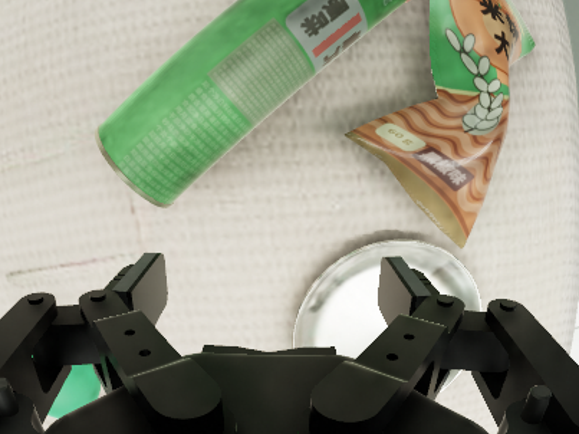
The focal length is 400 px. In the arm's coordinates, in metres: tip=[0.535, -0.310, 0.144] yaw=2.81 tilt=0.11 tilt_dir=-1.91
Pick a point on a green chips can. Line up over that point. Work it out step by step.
Green chips can: at (234, 49)
Spot straight below the gripper: (274, 223)
Gap right in the picture ≈ -0.020 m
Gap up in the picture ≈ 0.099 m
Picture right, in the arm's axes = (cos(yaw), sin(yaw)) = (cos(2.81), sin(2.81)) = (-0.946, 0.326)
Picture up, in the arm's axes = (-sin(yaw), cos(yaw)) = (-0.326, -0.946)
Move = gap right × picture right + gap up × picture up = -0.020 × (-0.946, 0.326) + 0.099 × (-0.326, -0.946) = (-0.013, -0.100) m
Target = tip + move = (0.535, -0.310) + (-0.013, -0.100) = (0.522, -0.410) m
Distance to move = √((-0.013)² + (-0.100)²) = 0.101 m
Lined up to begin with (within 0.02 m)? 0.101 ≥ 0.02, so no
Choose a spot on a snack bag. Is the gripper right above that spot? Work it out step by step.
Snack bag: at (446, 132)
Spot straight below the gripper: (274, 223)
Gap right in the picture ≈ 0.098 m
Gap up in the picture ≈ 0.061 m
Picture right, in the arm's axes = (cos(yaw), sin(yaw)) = (cos(2.81), sin(2.81)) = (-0.946, 0.326)
Picture up, in the arm's axes = (-sin(yaw), cos(yaw)) = (-0.326, -0.946)
Move = gap right × picture right + gap up × picture up = 0.098 × (-0.946, 0.326) + 0.061 × (-0.326, -0.946) = (-0.113, -0.026) m
Target = tip + move = (0.535, -0.310) + (-0.113, -0.026) = (0.422, -0.336) m
Distance to move = √((-0.113)² + (-0.026)²) = 0.116 m
Lined up (within 0.02 m)? 0.116 ≥ 0.02, so no
